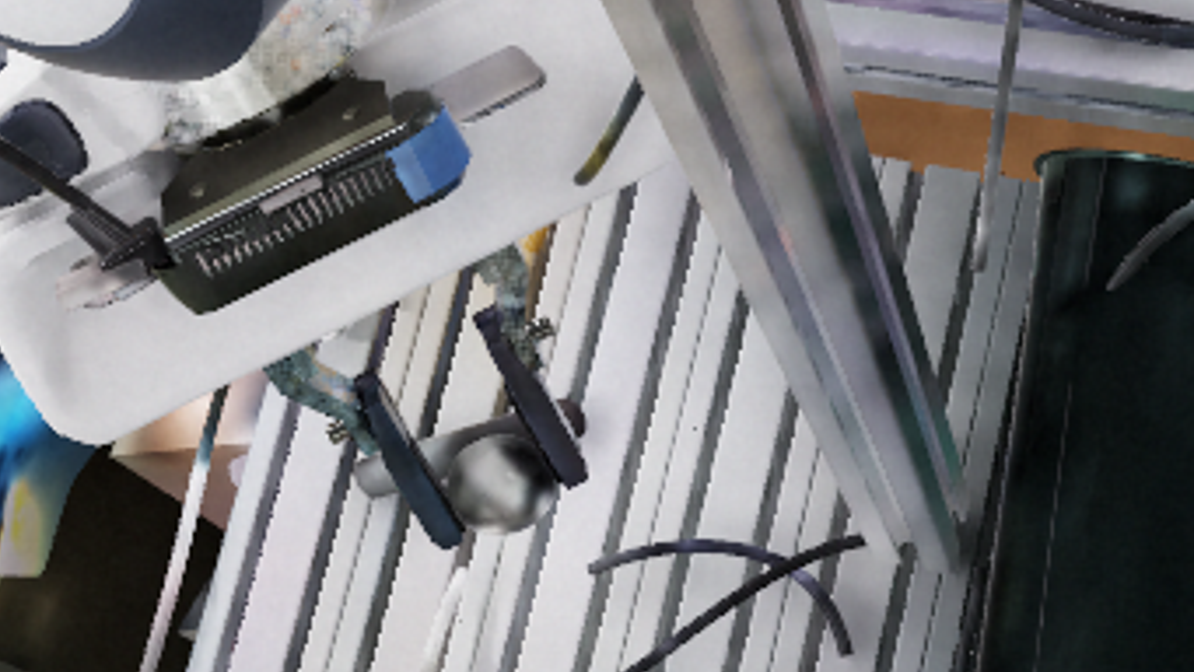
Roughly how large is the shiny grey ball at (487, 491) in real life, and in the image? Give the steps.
True span ≈ 3.3 cm
Endpoints: (451, 510), (545, 463)
Span in the image = √((545 - 451)² + (510 - 463)²) = 105 px
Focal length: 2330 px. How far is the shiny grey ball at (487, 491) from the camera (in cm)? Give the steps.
Distance from the camera = focal length × true span / span in the image = 2330 × 3.3 / 105 = 73.2 cm
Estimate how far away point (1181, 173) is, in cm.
74.4
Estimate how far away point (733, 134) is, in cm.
49.0
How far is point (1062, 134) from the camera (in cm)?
161.6
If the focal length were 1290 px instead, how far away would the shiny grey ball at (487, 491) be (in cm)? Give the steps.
Distance from the camera = focal length × true span / span in the image = 1290 × 3.3 / 105 = 40.5 cm
